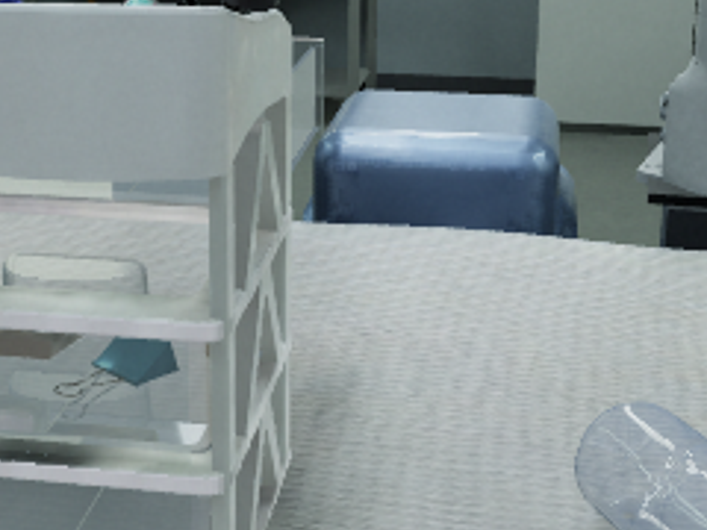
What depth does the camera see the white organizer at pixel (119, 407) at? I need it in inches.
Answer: 21.5
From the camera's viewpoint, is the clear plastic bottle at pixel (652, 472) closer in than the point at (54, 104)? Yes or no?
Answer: No
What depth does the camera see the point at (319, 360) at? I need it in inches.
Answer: 32.2
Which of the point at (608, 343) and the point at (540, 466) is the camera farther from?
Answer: point at (608, 343)
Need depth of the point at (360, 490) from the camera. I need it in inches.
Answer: 26.6
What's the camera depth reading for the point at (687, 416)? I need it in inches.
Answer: 30.0
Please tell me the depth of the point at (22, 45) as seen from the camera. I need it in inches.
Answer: 19.6
